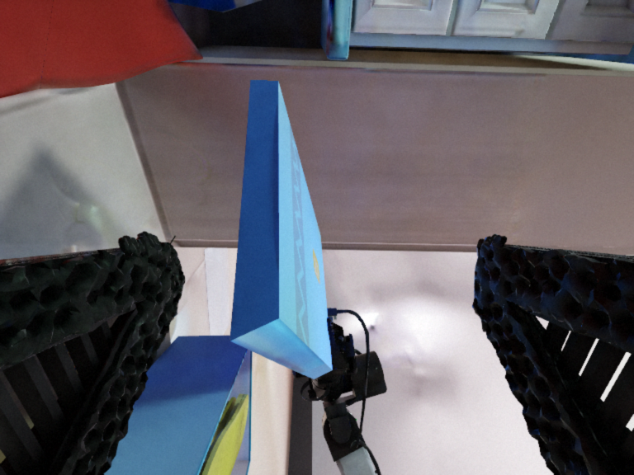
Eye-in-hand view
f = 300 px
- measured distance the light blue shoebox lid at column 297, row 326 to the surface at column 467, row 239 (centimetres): 52.1
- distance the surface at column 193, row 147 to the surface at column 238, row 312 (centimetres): 41.6
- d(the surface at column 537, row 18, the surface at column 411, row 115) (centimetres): 21.8
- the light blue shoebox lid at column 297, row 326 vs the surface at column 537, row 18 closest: light blue shoebox lid at column 297, row 326
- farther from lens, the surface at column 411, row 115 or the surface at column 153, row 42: surface at column 411, row 115
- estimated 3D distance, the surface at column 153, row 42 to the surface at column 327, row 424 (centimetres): 62.4
